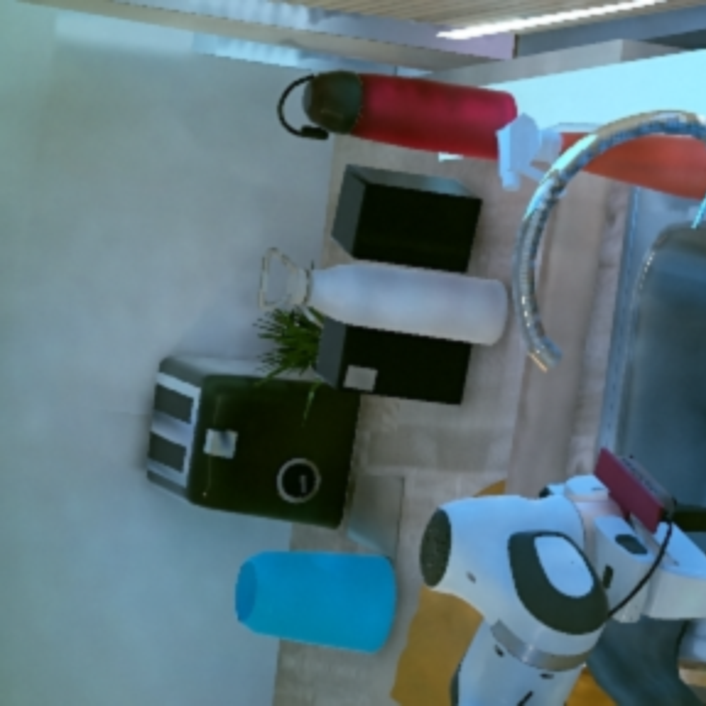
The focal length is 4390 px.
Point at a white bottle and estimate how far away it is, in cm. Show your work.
Pixel: (481, 317)
Edges: (379, 328), (388, 267)
Span in the image = √((388 - 379)² + (328 - 267)²) = 62 px
Physical span ≈ 6.8 cm
Distance from the camera = focal length · physical span / span in the image = 4390 · 6.8 / 62 = 481.5 cm
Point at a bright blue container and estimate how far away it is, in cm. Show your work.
Pixel: (319, 592)
Edges: (235, 596), (394, 604)
Span in the image = √((394 - 235)² + (604 - 596)²) = 159 px
Physical span ≈ 18.8 cm
Distance from the camera = focal length · physical span / span in the image = 4390 · 18.8 / 159 = 519.1 cm
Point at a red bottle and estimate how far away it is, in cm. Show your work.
Pixel: (479, 111)
Edges: (393, 144), (401, 76)
Span in the image = √((401 - 393)² + (144 - 76)²) = 68 px
Physical span ≈ 7.6 cm
Distance from the camera = focal length · physical span / span in the image = 4390 · 7.6 / 68 = 490.6 cm
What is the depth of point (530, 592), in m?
3.73
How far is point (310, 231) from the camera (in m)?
5.47
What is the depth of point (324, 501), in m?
5.28
